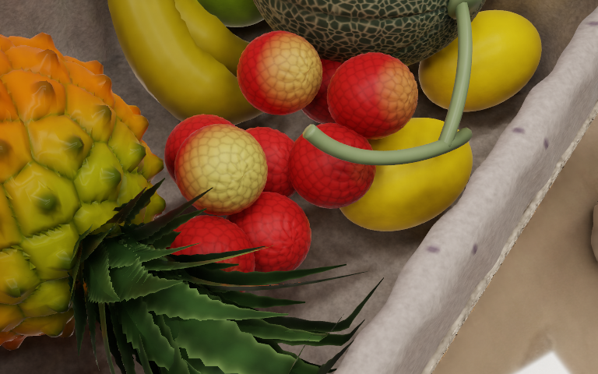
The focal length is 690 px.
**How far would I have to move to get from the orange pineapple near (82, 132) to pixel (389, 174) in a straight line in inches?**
Around 5.3 inches.

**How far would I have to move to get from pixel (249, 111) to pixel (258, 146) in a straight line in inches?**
Around 3.1 inches.

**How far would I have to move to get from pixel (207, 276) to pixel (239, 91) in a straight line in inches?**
Around 5.1 inches.

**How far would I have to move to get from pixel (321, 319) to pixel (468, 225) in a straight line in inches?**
Around 5.1 inches.

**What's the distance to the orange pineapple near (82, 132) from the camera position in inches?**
It's 9.0 inches away.

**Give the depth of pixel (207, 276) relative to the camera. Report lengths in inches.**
8.9 inches, roughly.

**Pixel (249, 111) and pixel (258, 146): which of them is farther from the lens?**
It's pixel (249, 111).

